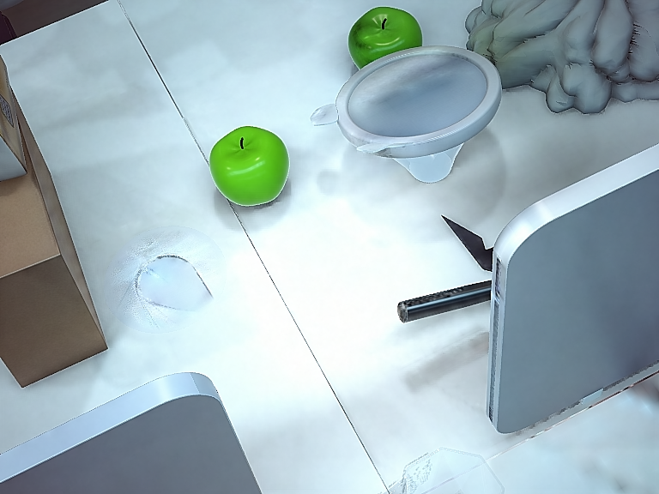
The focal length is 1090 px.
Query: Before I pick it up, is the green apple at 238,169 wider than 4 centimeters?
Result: Yes.
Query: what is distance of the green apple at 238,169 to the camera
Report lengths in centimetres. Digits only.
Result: 105.8
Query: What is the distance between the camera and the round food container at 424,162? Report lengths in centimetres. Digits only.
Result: 106.1
